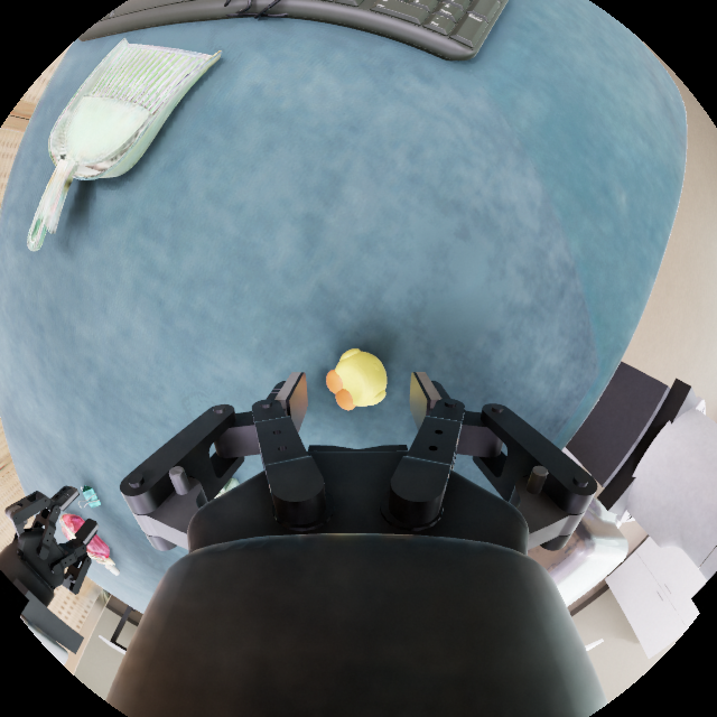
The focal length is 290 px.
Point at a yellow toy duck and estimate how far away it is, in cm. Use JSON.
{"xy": [359, 387], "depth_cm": 16.1}
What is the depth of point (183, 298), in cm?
17.2
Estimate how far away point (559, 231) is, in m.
0.156
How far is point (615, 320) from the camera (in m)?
0.174
